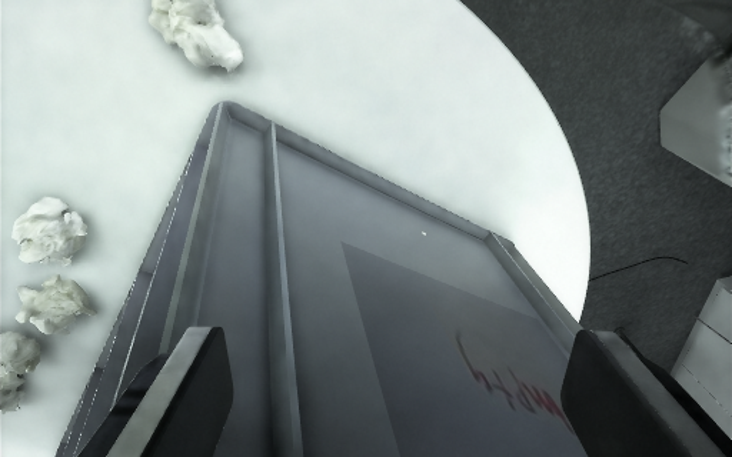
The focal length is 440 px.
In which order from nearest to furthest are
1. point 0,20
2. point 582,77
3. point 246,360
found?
point 246,360
point 0,20
point 582,77

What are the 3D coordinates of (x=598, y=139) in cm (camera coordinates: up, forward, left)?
(27.8, 135.8, -72.4)

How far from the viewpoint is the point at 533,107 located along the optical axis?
458 millimetres

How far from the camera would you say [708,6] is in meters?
1.18

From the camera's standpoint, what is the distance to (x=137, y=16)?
0.34 m

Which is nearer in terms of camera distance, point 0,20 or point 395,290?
point 395,290

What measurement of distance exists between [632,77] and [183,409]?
150.5 cm

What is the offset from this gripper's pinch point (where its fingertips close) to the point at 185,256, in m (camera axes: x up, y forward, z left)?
(0.013, 0.095, 0.089)

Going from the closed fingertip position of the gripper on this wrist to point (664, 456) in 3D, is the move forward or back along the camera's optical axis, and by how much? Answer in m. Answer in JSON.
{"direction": "back", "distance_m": 0.039}

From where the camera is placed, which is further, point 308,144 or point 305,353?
point 308,144

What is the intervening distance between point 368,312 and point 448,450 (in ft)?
0.29

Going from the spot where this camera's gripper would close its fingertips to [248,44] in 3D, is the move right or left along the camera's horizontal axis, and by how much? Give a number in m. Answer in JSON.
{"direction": "left", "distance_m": 0.107}

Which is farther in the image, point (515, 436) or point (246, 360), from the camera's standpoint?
point (515, 436)

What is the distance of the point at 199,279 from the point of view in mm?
202

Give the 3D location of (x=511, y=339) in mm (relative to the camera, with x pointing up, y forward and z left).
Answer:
(-88, 346, -115)

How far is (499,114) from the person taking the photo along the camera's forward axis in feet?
1.49

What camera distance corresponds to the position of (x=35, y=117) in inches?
14.58

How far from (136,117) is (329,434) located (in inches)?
13.25

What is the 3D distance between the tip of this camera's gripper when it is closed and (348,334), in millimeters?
135

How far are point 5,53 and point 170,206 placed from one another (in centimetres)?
17.0

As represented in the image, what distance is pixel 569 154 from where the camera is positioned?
501 millimetres

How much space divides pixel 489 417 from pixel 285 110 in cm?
30.8

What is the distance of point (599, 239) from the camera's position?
1.61 metres

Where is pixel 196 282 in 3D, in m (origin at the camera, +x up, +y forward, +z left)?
(-0.024, 0.198, 0.077)

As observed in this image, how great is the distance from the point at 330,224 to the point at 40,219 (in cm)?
28.3

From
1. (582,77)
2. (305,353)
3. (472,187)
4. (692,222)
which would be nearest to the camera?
(305,353)

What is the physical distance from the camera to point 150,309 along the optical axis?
22.4 cm
